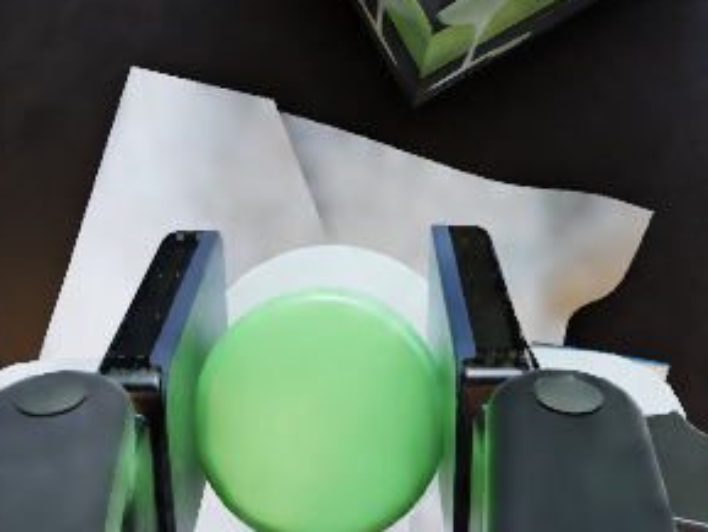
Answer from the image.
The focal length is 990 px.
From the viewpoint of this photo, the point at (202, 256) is 0.11 m away.
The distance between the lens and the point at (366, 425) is 0.10 m.
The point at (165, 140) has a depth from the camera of 0.29 m.
